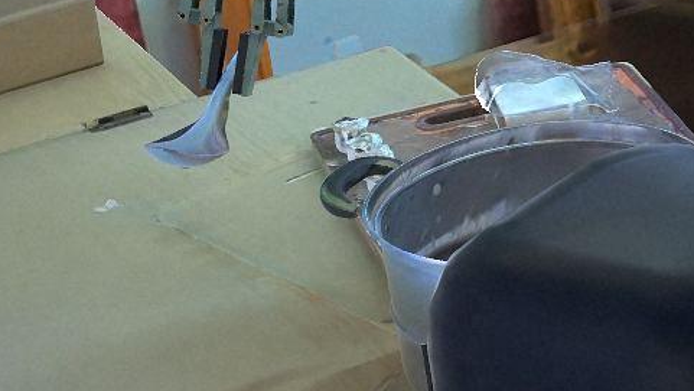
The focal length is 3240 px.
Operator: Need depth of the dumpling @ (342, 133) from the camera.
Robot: 9.3 ft
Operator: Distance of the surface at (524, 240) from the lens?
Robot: 6.2 ft
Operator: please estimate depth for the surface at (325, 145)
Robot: 9.4 ft
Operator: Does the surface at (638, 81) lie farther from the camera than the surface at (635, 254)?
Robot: yep
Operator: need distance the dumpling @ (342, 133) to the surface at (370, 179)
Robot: 0.3 ft
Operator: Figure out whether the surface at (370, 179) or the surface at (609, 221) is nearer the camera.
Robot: the surface at (609, 221)
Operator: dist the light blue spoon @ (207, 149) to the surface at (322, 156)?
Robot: 1.0 ft
